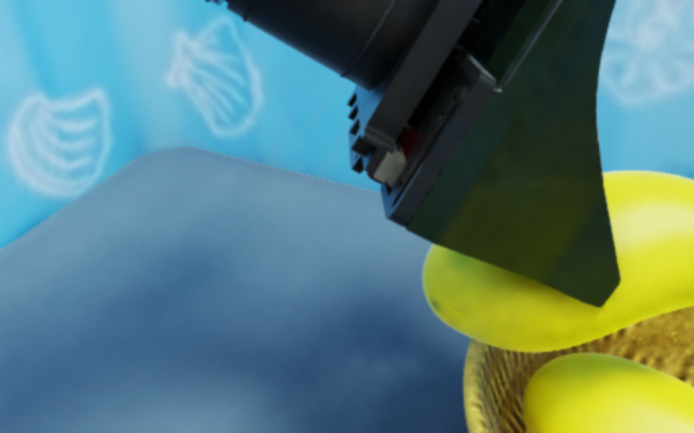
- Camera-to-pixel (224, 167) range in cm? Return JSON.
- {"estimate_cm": 59.2}
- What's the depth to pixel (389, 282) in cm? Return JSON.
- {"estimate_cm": 45.5}
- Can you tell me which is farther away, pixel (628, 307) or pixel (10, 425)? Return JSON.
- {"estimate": "pixel (10, 425)"}
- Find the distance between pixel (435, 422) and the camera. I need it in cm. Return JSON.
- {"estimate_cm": 36.2}
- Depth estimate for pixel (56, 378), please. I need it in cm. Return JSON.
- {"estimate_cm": 40.8}
